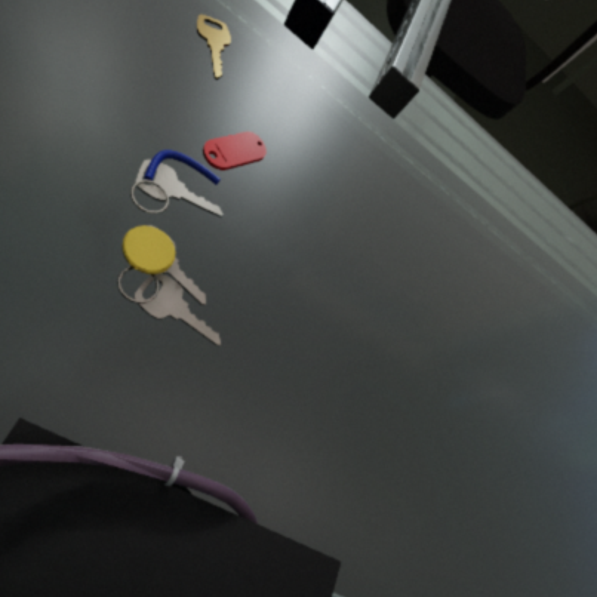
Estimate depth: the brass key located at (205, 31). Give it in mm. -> 303 mm.
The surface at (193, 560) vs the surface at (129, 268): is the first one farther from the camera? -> No.
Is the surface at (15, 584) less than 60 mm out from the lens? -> No.
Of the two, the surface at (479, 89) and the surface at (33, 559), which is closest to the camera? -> The surface at (33, 559).
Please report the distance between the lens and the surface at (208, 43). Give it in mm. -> 301 mm.
